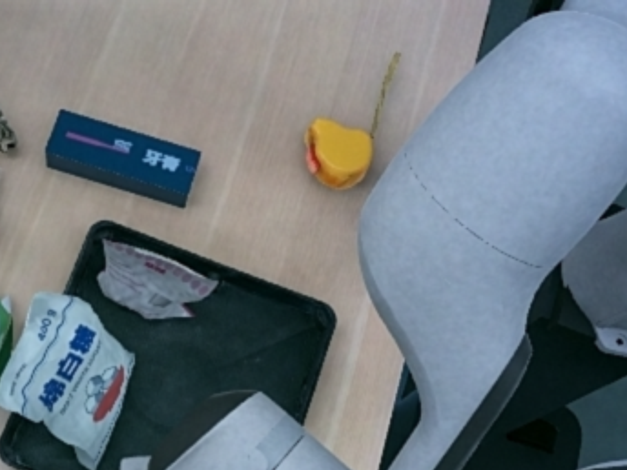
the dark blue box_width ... 6.5 cm
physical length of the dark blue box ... 16.1 cm
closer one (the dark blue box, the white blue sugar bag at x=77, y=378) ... the white blue sugar bag
